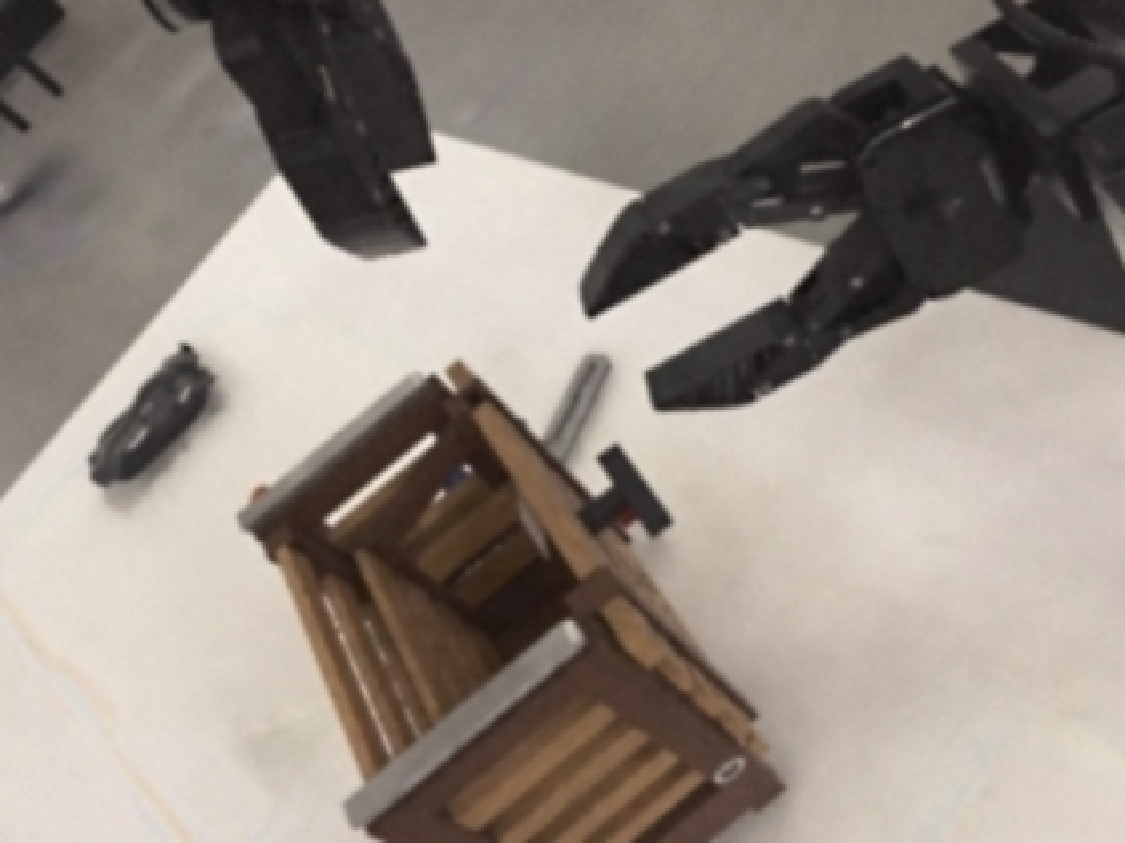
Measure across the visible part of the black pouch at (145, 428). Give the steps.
True span ≈ 11.6 cm
Edge pixels: (98, 483), (199, 367)
Apparent span = sqrt((199 - 98)^2 + (483 - 367)^2) = 154 px
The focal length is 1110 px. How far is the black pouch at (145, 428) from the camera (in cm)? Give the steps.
Distance from the camera = focal length * true span / apparent span = 1110 * 11.6 / 154 = 83.6 cm
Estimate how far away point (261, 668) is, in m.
0.71
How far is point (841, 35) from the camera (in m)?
1.93
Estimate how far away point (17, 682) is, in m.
0.80
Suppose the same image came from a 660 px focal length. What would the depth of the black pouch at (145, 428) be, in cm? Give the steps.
Distance from the camera = focal length * true span / apparent span = 660 * 11.6 / 154 = 49.7 cm
